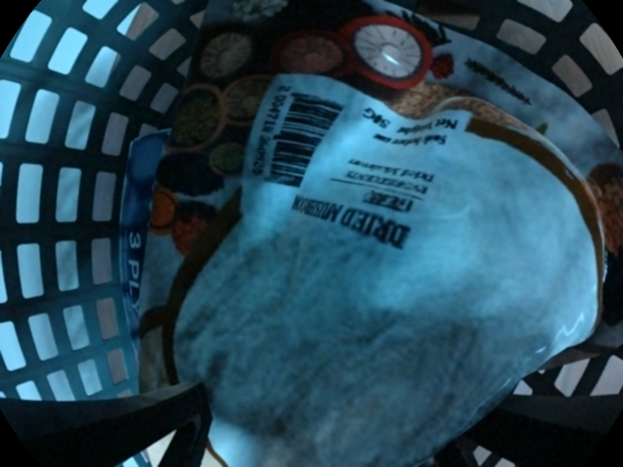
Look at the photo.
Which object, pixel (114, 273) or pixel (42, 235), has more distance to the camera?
Pixel (114, 273).

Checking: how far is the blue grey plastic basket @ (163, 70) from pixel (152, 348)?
134 millimeters.

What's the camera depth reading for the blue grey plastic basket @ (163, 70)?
96 millimeters.

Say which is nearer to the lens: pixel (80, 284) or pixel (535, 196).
Pixel (535, 196).

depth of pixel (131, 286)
85 millimeters.

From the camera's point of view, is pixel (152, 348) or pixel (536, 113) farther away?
Pixel (152, 348).

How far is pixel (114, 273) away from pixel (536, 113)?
195 millimeters.

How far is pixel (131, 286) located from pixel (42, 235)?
56 millimeters.

